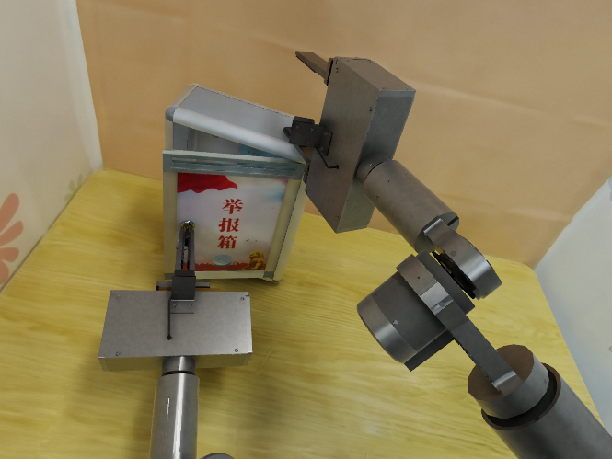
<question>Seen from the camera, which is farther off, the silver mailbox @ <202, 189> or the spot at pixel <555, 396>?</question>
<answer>silver mailbox @ <202, 189></answer>
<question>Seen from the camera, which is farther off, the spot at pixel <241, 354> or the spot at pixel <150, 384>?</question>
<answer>spot at pixel <150, 384></answer>
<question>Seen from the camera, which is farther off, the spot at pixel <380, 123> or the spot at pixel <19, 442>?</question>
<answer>spot at pixel <19, 442></answer>
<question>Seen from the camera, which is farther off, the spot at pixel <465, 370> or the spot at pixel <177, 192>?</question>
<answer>spot at pixel <465, 370></answer>
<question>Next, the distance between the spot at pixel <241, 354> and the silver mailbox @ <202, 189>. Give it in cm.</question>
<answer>22.2</answer>
